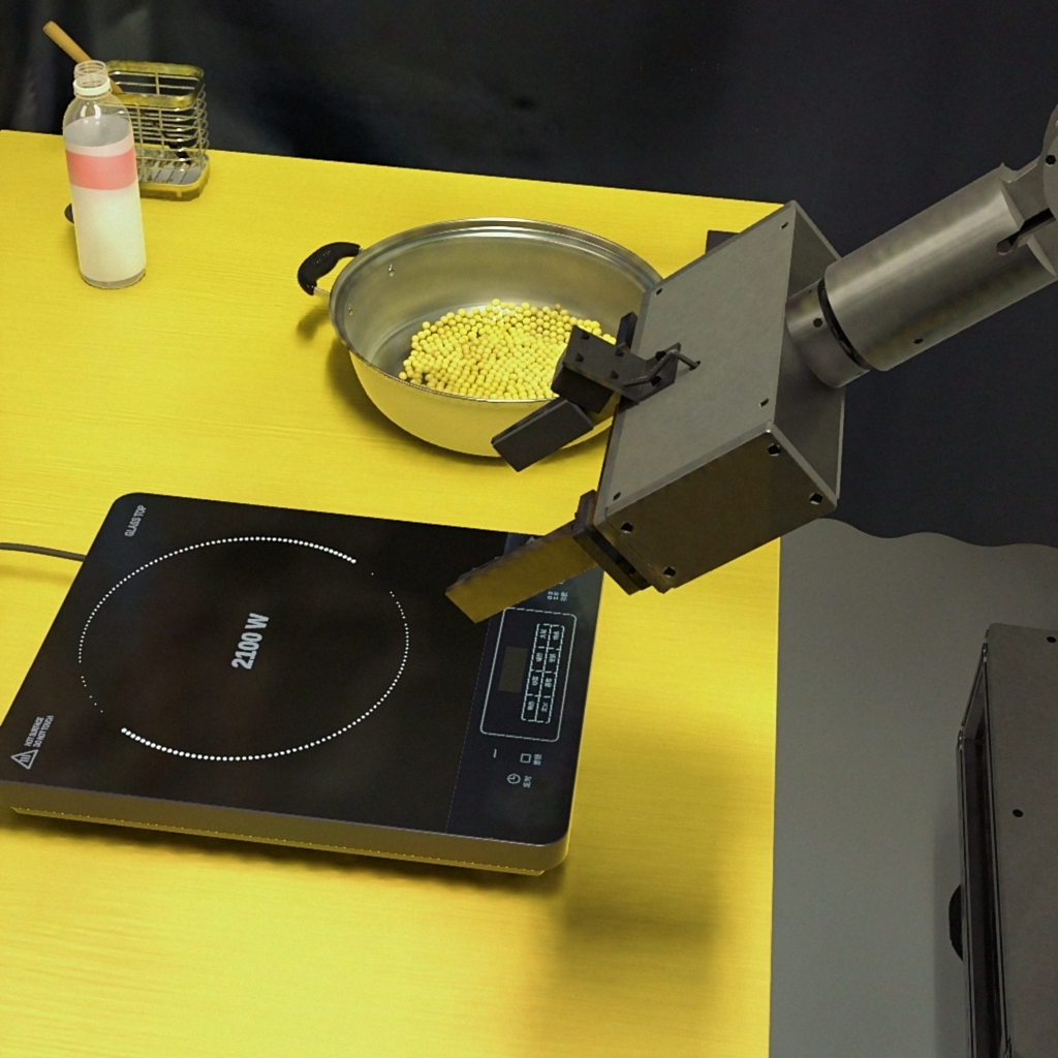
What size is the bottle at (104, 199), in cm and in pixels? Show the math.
Actual span ≈ 19.8 cm
Edges: (90, 61), (114, 288)
Span in the image = √((114 - 90)² + (288 - 61)²) = 228 px
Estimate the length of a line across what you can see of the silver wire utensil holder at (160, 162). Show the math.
Actual span ≈ 13.0 cm
Edges: (154, 62), (163, 195)
Span in the image = √((163 - 154)² + (195 - 62)²) = 133 px
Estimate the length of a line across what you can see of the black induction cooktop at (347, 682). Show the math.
Actual span ≈ 35.3 cm
Edges: (41, 645), (586, 711)
Span in the image = √((586 - 41)² + (711 - 645)²) = 549 px
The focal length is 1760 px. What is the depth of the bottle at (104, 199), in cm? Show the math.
Distance from the camera = focal length · actual span / span in the image = 1760 · 19.8 / 228 = 152.8 cm
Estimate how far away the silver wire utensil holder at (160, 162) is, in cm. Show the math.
Distance from the camera = focal length · actual span / span in the image = 1760 · 13.0 / 133 = 172.0 cm
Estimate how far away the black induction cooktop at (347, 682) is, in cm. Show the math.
Distance from the camera = focal length · actual span / span in the image = 1760 · 35.3 / 549 = 113.2 cm
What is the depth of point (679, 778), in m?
1.139
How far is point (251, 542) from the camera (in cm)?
122.2
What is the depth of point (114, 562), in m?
1.199
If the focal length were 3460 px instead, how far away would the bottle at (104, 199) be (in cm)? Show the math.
Distance from the camera = focal length · actual span / span in the image = 3460 · 19.8 / 228 = 300.5 cm
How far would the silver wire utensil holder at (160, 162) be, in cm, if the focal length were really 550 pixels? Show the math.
Distance from the camera = focal length · actual span / span in the image = 550 · 13.0 / 133 = 53.8 cm
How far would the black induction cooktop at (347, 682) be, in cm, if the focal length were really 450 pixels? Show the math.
Distance from the camera = focal length · actual span / span in the image = 450 · 35.3 / 549 = 28.9 cm
